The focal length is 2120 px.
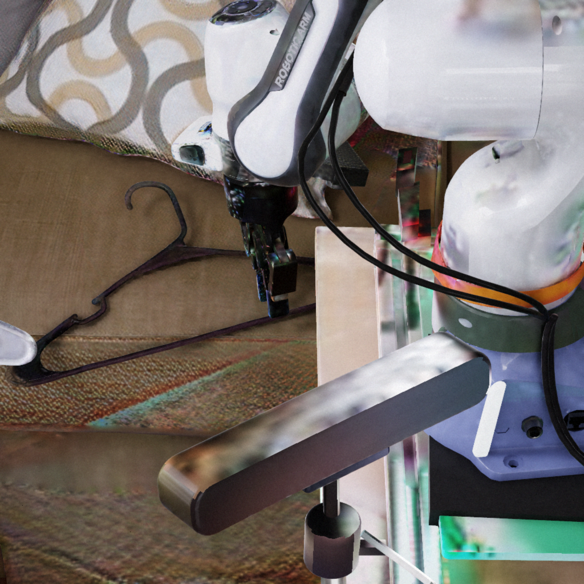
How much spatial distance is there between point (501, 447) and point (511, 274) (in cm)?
16.7

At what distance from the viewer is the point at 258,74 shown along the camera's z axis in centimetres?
208.8

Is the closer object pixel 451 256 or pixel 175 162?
pixel 451 256

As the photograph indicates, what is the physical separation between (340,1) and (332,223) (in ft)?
1.36

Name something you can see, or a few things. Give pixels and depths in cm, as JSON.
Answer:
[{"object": "dark clothes hanger", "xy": [179, 251], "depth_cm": 236.7}]

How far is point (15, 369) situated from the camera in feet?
7.45

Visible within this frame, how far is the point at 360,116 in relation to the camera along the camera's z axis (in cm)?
207.2

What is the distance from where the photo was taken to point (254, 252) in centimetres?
226.2

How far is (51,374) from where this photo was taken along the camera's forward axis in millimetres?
2268

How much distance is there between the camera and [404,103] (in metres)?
1.50

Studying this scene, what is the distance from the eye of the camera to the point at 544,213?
5.119ft

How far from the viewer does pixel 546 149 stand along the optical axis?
1548 millimetres

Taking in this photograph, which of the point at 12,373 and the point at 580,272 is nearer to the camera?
the point at 580,272

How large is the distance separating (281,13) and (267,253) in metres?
0.27

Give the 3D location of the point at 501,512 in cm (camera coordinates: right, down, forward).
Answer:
(16.3, 17.2, 165.1)

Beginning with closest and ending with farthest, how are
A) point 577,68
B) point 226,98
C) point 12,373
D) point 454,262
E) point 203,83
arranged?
1. point 577,68
2. point 454,262
3. point 226,98
4. point 12,373
5. point 203,83

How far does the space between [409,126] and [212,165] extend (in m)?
0.68

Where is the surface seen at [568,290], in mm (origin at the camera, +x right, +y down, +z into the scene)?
(212, -2, 1621)
